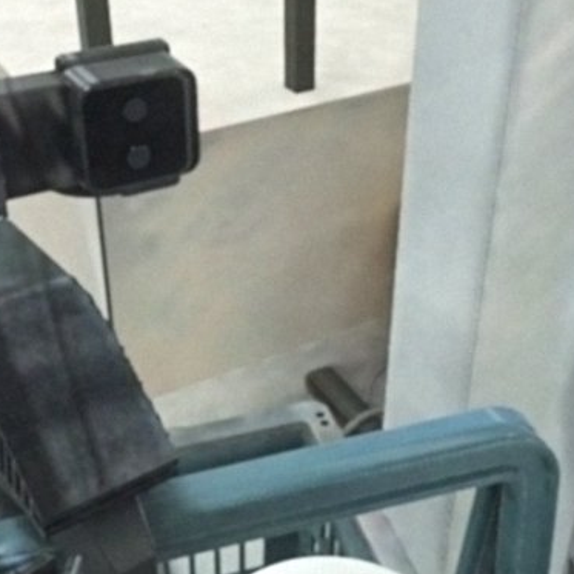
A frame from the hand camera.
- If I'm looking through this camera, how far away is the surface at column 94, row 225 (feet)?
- 3.8ft.
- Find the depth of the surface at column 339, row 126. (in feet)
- 4.1ft.
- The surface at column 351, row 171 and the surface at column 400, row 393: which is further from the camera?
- The surface at column 351, row 171.
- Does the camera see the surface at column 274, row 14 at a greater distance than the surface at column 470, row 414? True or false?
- True.
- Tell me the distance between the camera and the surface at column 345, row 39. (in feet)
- 4.6ft.
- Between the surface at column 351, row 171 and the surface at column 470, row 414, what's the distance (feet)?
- 3.6ft.
